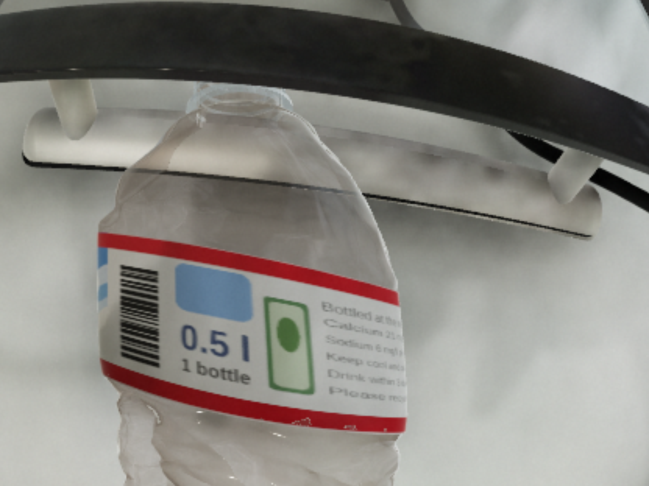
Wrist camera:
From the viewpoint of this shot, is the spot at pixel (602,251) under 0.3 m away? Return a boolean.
true
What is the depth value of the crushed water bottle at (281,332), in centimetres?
9.5 cm
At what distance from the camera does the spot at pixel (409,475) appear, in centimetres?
14.0 cm
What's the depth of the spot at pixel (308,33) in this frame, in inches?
4.0 in
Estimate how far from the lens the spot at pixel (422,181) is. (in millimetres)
130 mm
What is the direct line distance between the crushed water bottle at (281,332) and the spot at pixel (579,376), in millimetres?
132 mm
